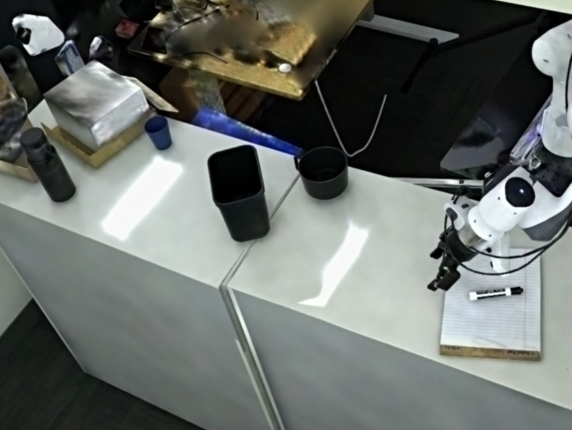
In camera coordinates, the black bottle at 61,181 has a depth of 2.3 m.
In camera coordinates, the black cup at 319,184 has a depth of 2.2 m.
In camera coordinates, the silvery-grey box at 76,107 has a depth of 2.4 m.
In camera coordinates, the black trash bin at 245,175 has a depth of 2.2 m.
